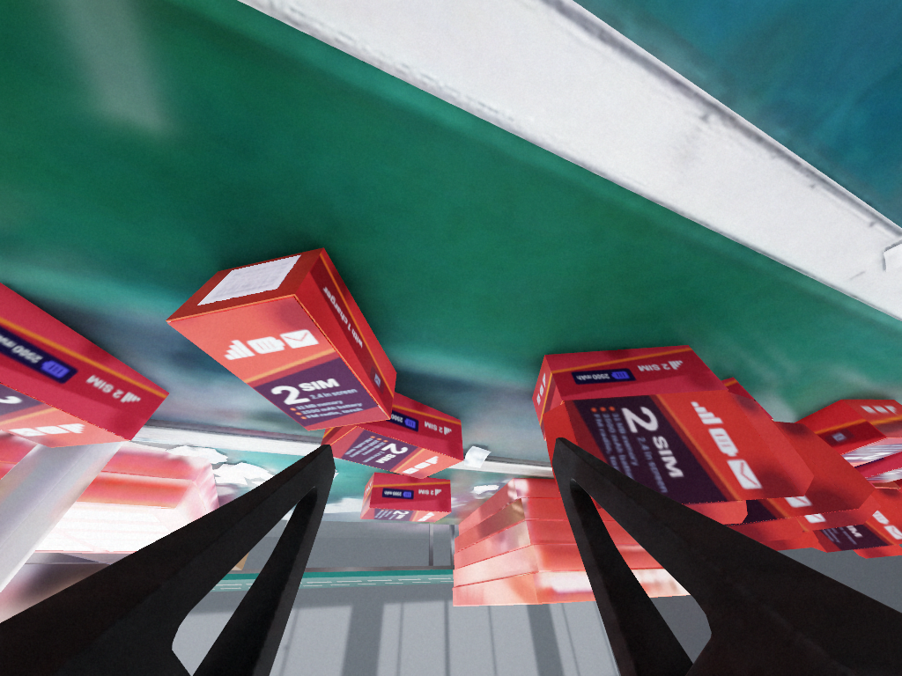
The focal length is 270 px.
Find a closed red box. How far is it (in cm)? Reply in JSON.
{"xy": [336, 360], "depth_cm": 18.0}
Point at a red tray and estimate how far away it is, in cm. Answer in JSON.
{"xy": [538, 531], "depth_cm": 45.1}
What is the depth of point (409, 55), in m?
0.112
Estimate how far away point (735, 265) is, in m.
0.202
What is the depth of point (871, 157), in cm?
14.7
